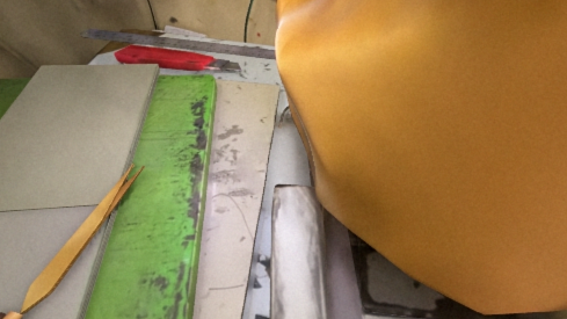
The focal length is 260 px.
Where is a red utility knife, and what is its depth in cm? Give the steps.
Location: (183, 64)
Edge pixels: (113, 53), (239, 66)
Size in pixels = √((239 - 113)² + (66 - 53)²) = 127 px
Actual size ≈ 17.0 cm
Depth = focal length · actual size / size in pixels = 260 · 17.0 / 127 = 34.8 cm
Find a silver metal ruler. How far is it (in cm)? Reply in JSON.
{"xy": [95, 31], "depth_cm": 40.2}
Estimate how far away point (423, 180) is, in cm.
9.9
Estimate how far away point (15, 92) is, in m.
0.28
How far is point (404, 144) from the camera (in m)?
0.10
